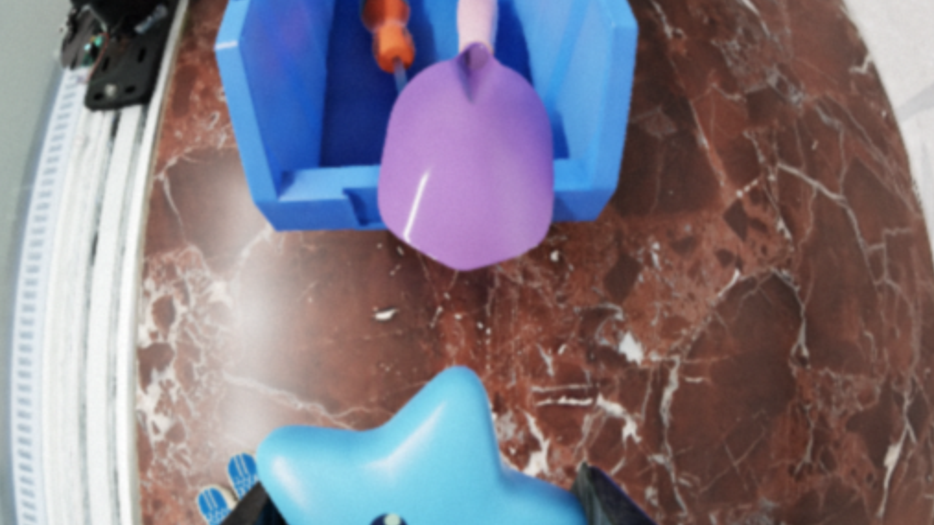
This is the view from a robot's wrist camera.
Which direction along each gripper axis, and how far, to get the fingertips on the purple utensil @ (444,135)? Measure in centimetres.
Right 0.8 cm, up 4.9 cm, forward 12.2 cm.
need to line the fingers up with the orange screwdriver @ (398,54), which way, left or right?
Left.
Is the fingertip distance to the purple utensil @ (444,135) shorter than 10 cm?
No.
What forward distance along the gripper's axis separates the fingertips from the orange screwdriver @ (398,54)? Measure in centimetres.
~19.5 cm.
